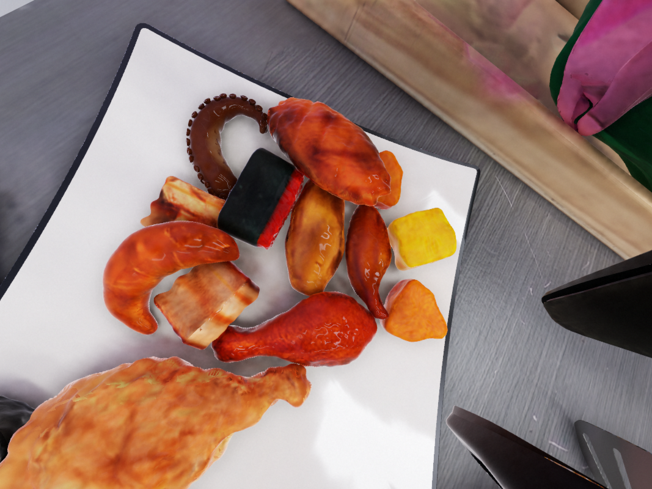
Depth of the orange shrimp at pixel (154, 262) from the viewer?
Options: 2.6 cm | 10.1 cm | 6.4 cm | 4.1 cm
10.1 cm

What distance is the striped pork belly slice at pixel (220, 304) from the camera at?
Options: 10.1 cm | 41.1 cm | 20.4 cm
10.1 cm

How far does the yellow pineapple chunk at pixel (406, 234) sit from the striped pork belly slice at pixel (220, 304)?
Options: 9.7 cm | 20.6 cm
9.7 cm

Could you work out the distance between the spot at (553, 106) and the red brown chicken drumstick at pixel (342, 337)?
Options: 46.3 cm | 28.3 cm
28.3 cm

What's the distance to the red brown chicken drumstick at pixel (342, 337) from the camera position?
Options: 10.9 cm | 5.3 cm
10.9 cm

Find the distance between the yellow pineapple chunk at pixel (406, 234) and the camera.
Options: 18.7 cm | 12.4 cm
12.4 cm

Report the depth value at the spot at (142, 112).
Options: 6.5 cm | 12.9 cm
12.9 cm

Tell me the distance from the viewpoint to the spot at (252, 472).
Options: 1.4 cm | 11.0 cm | 5.5 cm | 2.8 cm
11.0 cm

